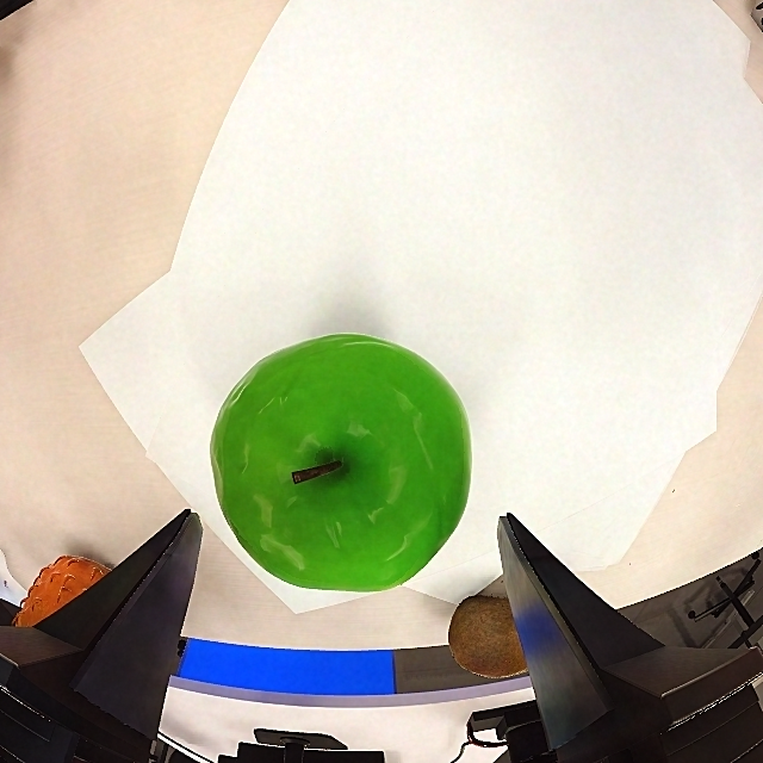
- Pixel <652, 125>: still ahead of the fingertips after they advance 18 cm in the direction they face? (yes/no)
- No.
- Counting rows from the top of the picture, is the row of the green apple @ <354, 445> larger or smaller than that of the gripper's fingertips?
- Smaller.
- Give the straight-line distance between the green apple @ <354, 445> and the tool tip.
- 3.1 cm.
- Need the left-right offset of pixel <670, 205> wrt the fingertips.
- 14.5 cm right.
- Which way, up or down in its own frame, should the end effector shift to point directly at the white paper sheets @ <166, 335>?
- Up.
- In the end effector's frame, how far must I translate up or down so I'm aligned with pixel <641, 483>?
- 5.3 cm down.
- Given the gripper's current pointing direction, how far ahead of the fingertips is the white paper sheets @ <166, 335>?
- 7.0 cm.
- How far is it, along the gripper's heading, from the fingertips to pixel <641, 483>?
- 6.9 cm.
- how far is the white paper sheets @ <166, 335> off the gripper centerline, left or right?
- 7.8 cm left.
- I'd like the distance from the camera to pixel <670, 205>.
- 13.0 cm.
